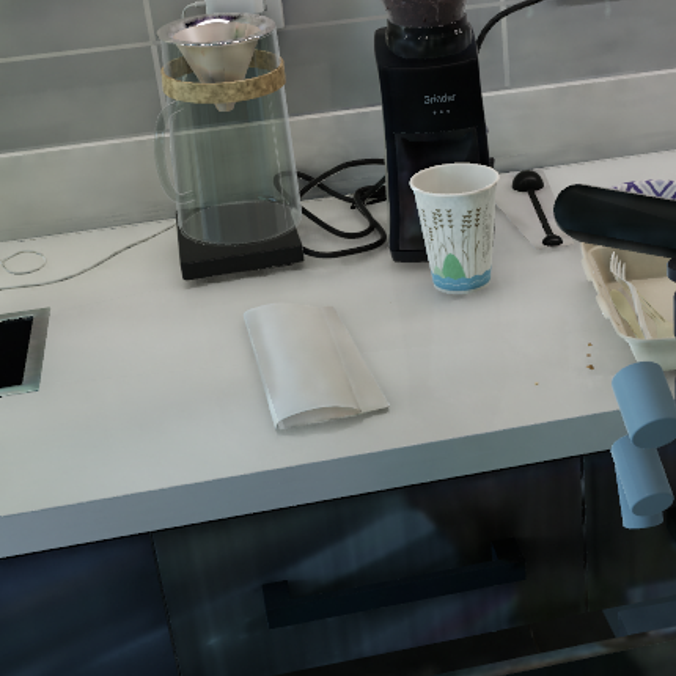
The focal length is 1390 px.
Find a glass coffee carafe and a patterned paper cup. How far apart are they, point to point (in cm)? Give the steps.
Glass coffee carafe: at (211, 106), depth ~ 141.2 cm
Patterned paper cup: at (470, 214), depth ~ 135.9 cm
Difference across the image ~ 28.9 cm
Depth difference = 141.2 - 135.9 = 5.3 cm
Distance = sqrt(difference across the image**2 + depth difference**2) = sqrt(28.9**2 + 5.3**2) = 29.4 cm
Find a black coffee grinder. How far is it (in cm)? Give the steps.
Position in the image: (414, 95)
Edges: (382, 108), (482, 102)
Span in pixels = sqrt((482 - 382)**2 + (108 - 102)**2) = 100 px
Real span ~ 10.2 cm
Distance = focal length * real span / span in pixels = 1390 * 10.2 / 100 = 141.8 cm
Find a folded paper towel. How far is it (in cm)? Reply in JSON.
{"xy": [301, 356], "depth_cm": 126.9}
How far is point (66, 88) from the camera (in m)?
1.556
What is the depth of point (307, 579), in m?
1.200
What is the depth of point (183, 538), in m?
1.153
